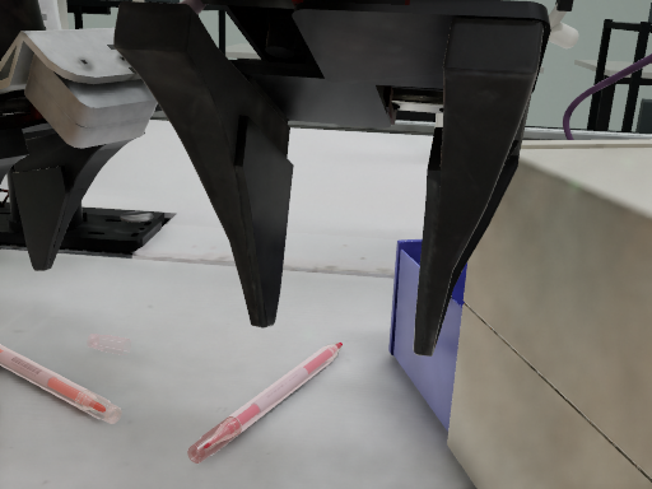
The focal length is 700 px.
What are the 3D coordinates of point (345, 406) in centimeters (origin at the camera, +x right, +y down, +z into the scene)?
(1.1, 9.3, 40.3)

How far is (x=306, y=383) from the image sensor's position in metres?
0.425

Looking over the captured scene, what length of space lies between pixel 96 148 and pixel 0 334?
17.5 cm

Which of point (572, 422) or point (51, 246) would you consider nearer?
point (572, 422)

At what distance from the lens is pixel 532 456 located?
0.932 feet

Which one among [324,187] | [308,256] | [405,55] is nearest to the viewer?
[405,55]

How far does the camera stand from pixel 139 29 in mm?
179

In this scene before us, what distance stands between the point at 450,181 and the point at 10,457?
272 millimetres

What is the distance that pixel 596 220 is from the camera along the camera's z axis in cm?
23.7

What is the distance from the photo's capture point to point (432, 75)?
201 millimetres

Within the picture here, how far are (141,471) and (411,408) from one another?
154 millimetres

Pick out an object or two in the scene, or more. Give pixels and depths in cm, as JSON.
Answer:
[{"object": "orange red pen", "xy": [12, 359], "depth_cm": 41.9}]

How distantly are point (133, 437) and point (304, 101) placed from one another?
0.215m

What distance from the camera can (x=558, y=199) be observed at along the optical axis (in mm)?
258

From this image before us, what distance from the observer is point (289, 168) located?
26.6cm

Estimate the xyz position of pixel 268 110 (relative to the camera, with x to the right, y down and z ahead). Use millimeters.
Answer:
(-20, -47, 244)

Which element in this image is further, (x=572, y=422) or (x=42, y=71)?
(x=42, y=71)

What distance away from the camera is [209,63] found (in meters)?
0.191
